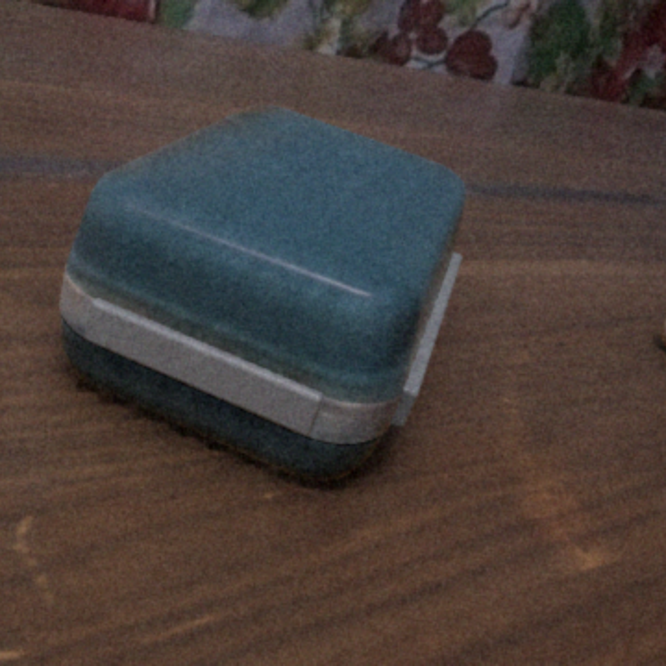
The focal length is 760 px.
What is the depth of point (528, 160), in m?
0.47
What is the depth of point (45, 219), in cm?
24.0
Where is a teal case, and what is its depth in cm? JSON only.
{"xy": [280, 354], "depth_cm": 14.8}
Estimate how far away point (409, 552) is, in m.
0.15
